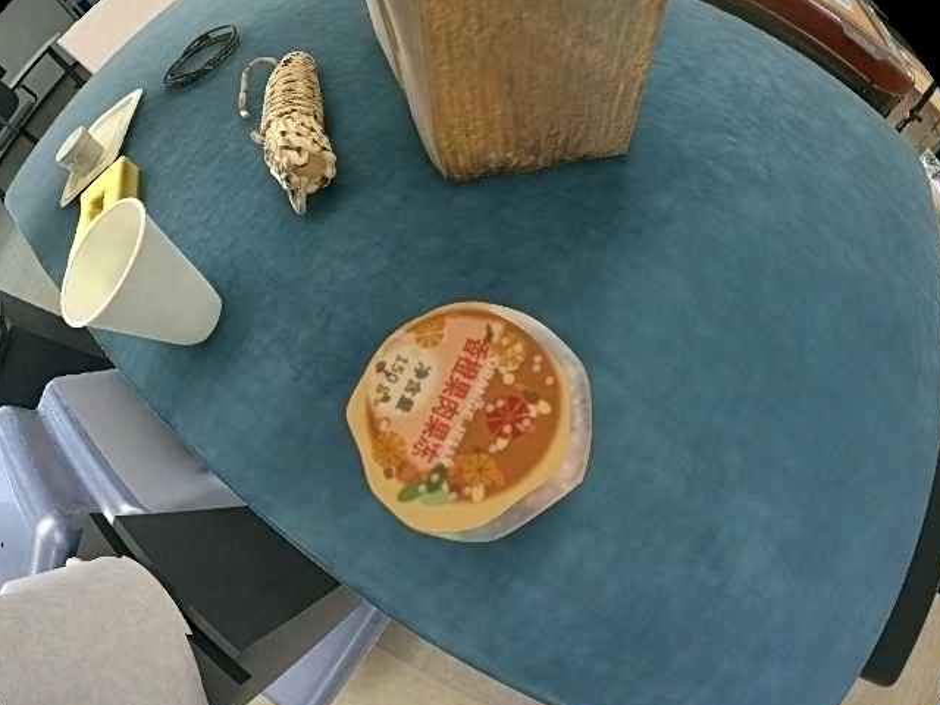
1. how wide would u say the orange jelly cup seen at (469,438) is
roughly 9 centimetres
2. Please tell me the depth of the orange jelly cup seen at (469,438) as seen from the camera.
roughly 14 centimetres
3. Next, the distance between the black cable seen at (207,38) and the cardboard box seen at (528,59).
roughly 53 centimetres
